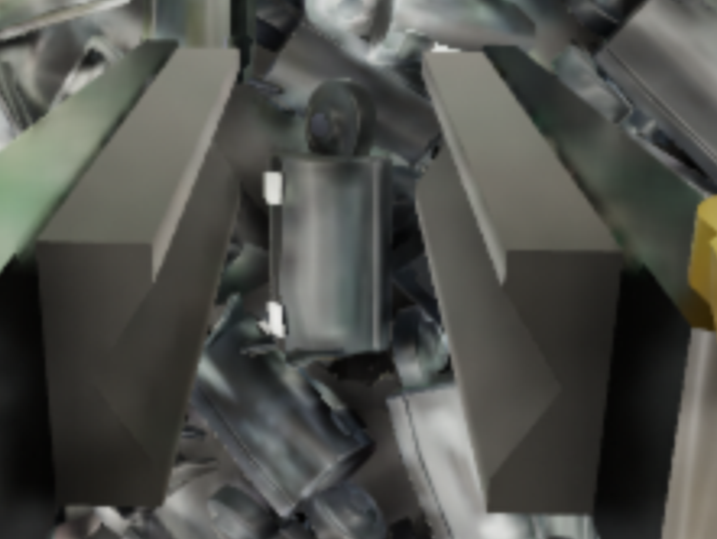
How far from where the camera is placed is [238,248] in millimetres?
144

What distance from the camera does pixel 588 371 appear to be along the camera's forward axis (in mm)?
72

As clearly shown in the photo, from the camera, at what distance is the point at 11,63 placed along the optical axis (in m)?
0.165

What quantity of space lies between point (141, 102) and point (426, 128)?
0.188 ft

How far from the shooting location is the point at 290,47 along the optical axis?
14.9 centimetres

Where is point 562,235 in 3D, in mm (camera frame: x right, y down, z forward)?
(14, -2, 71)

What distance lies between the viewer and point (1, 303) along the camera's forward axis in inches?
2.38

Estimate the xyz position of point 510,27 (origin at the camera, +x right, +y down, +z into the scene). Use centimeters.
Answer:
(2.1, -3.4, 14.5)

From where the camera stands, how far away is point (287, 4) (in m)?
0.154

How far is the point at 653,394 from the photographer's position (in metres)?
0.062

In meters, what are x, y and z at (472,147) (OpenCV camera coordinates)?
(0.010, -0.010, 0.090)

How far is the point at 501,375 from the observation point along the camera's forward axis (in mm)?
82

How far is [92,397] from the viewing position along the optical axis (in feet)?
0.235
